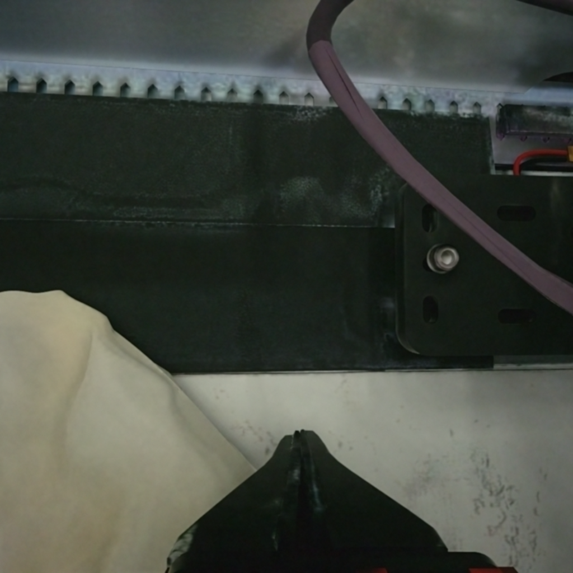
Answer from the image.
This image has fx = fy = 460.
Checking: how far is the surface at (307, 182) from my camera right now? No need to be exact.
It's 8 in away.

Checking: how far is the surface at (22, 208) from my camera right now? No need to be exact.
It's 7 in away.

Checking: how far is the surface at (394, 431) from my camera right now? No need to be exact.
It's 8 in away.

